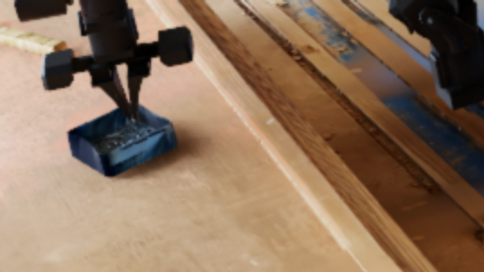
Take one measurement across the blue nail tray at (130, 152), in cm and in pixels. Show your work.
Real size ≈ 12.5 cm
Edge pixels: (77, 159), (167, 119)
Apparent size = √((167 − 77)² + (159 − 119)²) = 98 px
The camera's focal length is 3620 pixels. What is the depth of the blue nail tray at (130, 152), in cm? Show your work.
Distance from the camera = focal length × real size / apparent size = 3620 × 12.5 / 98 = 461.7 cm
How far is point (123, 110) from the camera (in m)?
4.456
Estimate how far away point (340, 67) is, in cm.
527.9
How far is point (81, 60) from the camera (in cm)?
443.4
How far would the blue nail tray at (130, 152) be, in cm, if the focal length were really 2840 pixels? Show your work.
Distance from the camera = focal length × real size / apparent size = 2840 × 12.5 / 98 = 362.2 cm
